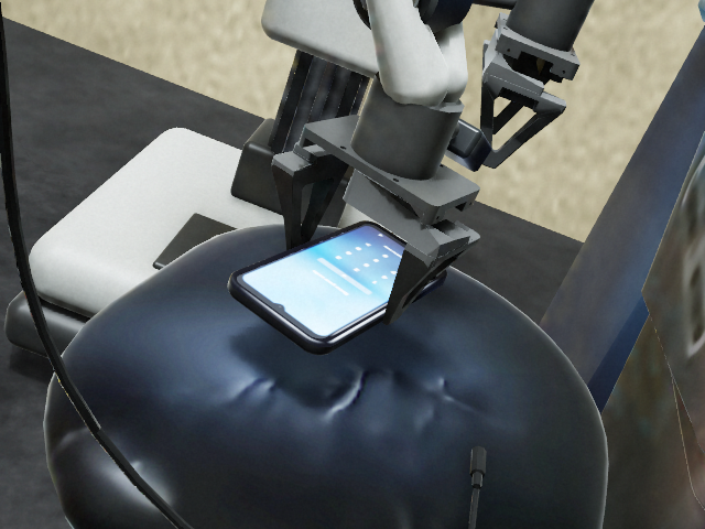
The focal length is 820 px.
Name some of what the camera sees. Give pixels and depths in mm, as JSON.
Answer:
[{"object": "black smartphone", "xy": [300, 279], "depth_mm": 531}, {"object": "black cable", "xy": [82, 408], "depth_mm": 292}]

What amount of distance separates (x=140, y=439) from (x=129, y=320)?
4.17 inches

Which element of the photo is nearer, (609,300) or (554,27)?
(554,27)

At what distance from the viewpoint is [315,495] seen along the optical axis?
1.492 feet

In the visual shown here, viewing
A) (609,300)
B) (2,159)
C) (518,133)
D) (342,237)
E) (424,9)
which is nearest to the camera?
(2,159)

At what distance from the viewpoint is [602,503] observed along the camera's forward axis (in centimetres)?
54.1

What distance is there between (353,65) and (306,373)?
0.487m

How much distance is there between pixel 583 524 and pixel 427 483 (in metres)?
0.102

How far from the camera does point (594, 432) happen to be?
0.600m

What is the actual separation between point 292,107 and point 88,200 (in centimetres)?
28.5

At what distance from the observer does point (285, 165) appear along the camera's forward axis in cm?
51.6

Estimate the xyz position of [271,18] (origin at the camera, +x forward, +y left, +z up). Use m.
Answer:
(0.918, 0.090, 0.275)

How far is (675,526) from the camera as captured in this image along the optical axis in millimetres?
524

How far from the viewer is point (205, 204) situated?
3.627 ft

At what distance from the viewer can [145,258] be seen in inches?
37.32

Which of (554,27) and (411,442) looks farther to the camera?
(554,27)

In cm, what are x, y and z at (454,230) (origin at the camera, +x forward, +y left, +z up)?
(50.4, -6.2, 2.1)

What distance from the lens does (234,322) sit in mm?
564
